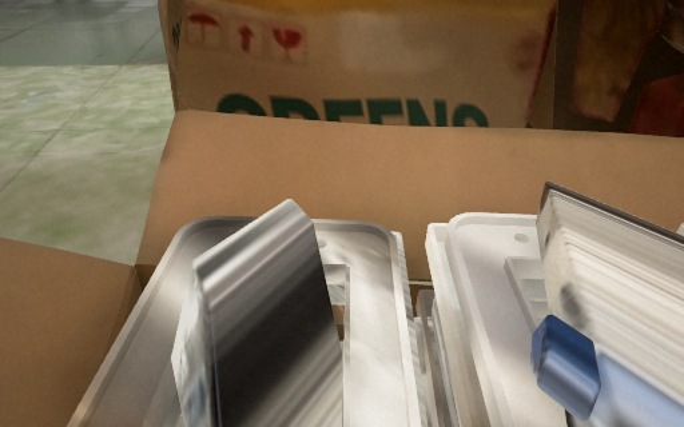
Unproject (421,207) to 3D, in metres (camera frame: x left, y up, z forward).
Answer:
(-0.031, 0.002, 0.173)

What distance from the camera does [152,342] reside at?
0.327ft

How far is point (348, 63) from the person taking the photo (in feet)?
1.222

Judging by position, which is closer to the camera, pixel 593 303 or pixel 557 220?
pixel 593 303

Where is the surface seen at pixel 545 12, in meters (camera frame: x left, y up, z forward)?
(-0.168, 0.166, 0.366)

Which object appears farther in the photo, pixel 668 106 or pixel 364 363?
pixel 668 106

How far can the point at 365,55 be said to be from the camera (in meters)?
0.368

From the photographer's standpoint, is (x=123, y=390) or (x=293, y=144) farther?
(x=293, y=144)

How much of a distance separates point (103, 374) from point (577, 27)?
65.3cm

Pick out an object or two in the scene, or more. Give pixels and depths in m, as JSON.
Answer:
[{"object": "rectangular block", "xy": [238, 342], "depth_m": 0.074}]

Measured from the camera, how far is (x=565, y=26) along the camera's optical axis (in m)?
0.566

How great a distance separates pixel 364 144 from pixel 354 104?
8.64 inches

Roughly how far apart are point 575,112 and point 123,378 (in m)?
0.446

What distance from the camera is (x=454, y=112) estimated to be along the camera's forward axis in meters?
0.404

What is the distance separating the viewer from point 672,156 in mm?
190

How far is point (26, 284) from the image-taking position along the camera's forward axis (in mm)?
142

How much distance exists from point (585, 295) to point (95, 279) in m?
0.146

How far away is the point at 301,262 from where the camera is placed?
88 millimetres
